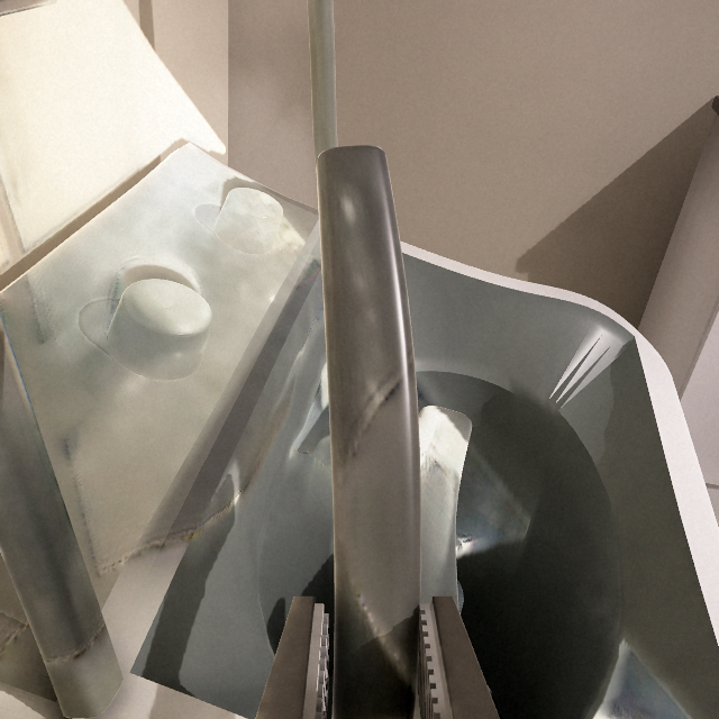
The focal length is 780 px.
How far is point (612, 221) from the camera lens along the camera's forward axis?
2.009 meters

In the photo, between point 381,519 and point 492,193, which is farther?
point 492,193

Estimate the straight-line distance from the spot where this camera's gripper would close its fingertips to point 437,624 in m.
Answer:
0.019

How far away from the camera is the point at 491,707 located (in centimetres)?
13.8

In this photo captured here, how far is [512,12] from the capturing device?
178.6 centimetres

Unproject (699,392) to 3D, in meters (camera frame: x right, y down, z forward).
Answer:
(0.741, 0.072, 1.701)

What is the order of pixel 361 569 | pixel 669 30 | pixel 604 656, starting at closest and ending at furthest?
pixel 361 569 < pixel 604 656 < pixel 669 30

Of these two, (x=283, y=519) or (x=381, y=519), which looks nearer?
(x=381, y=519)

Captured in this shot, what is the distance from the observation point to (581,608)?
2.242 feet

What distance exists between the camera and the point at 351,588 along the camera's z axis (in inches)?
6.72

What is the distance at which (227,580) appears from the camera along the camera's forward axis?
0.468 meters

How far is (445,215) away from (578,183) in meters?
0.345

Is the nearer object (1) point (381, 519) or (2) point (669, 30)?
(1) point (381, 519)

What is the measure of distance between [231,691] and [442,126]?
5.697 feet

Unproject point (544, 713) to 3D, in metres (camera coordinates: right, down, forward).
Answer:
(0.178, 0.341, 0.751)

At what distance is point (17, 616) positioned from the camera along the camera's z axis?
351 millimetres

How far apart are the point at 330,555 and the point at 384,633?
28.20 inches

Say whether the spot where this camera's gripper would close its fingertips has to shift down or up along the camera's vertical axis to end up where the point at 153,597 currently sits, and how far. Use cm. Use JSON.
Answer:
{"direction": "down", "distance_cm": 5.1}

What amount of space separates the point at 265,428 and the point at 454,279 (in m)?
0.314

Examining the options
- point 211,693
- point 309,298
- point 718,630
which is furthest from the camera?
point 309,298

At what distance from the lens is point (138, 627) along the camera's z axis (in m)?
0.368

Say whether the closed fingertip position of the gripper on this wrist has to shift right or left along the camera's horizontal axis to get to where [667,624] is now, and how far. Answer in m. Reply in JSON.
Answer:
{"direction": "right", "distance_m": 0.202}

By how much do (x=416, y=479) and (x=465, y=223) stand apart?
195.7 centimetres

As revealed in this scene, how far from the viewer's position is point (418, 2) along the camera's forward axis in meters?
1.807

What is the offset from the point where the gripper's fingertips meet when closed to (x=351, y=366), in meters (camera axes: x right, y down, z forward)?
(-0.005, -0.063, 0.004)

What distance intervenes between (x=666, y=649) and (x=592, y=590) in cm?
15.5

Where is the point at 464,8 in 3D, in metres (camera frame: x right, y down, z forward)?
(0.242, -0.809, 1.798)
